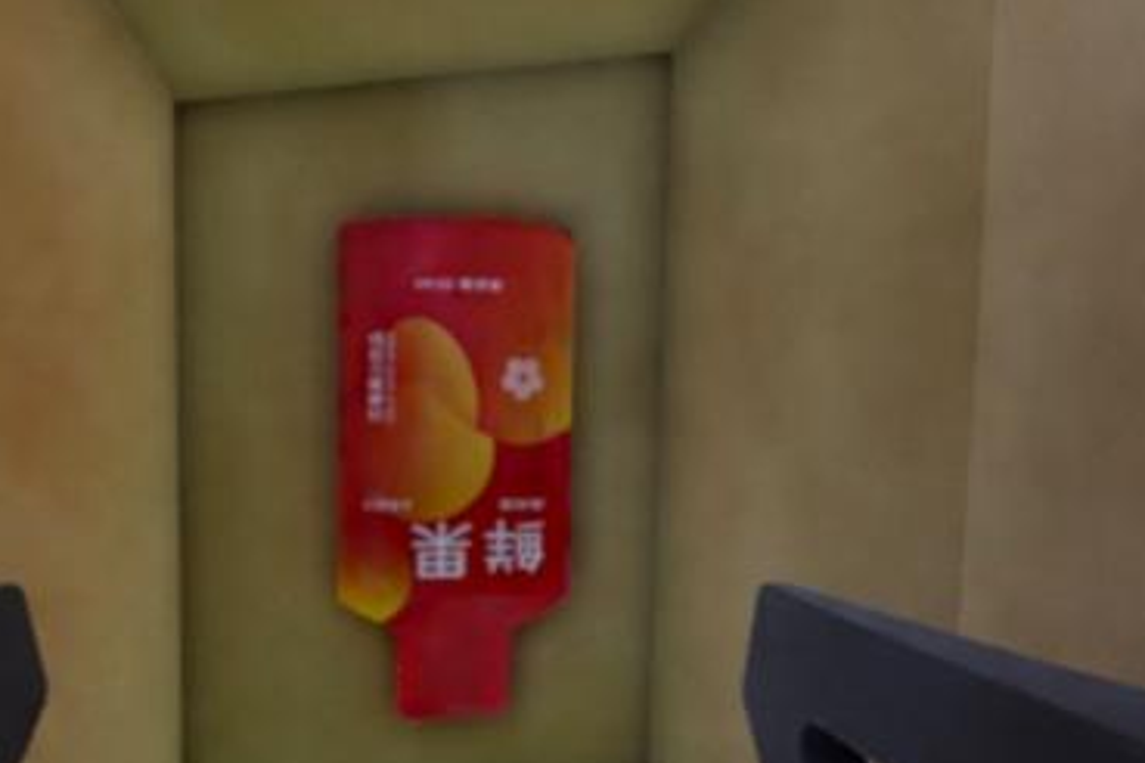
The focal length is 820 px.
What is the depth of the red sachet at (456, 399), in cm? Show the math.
Actual size: about 14.1 cm
Endpoints: (456, 217), (456, 716)
Apparent size = 716 - 217 = 499 px
Distance from the camera = focal length * actual size / apparent size = 820 * 14.1 / 499 = 23.2 cm
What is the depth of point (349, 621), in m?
0.24
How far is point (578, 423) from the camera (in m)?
0.24
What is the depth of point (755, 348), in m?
0.19
